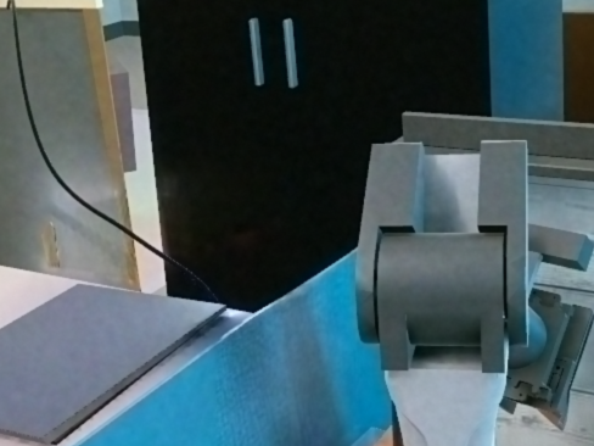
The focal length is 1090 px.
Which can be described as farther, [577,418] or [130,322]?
[130,322]

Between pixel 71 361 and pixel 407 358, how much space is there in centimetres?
61.9

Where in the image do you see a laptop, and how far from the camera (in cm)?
(43, 368), 112.2 cm

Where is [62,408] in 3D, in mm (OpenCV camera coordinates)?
(-221, 175, 1040)

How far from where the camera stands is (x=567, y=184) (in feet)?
3.393

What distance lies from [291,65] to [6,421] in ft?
3.256

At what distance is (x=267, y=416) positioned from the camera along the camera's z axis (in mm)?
1199

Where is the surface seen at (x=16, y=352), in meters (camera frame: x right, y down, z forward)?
(-0.297, 0.137, 1.162)

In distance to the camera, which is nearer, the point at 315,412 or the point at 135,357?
the point at 135,357

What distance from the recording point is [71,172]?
198.0 cm

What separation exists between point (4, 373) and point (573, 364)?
0.563 meters

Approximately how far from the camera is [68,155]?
1.969 m

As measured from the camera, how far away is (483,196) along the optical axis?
0.604m

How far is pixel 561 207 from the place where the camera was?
1.046 meters

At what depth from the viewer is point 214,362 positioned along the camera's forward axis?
1.118 meters

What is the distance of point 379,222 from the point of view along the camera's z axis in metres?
0.605

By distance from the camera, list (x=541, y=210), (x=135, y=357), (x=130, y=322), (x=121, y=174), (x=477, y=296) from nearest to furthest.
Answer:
(x=477, y=296) → (x=541, y=210) → (x=135, y=357) → (x=130, y=322) → (x=121, y=174)

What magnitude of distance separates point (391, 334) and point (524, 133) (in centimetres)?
49.6
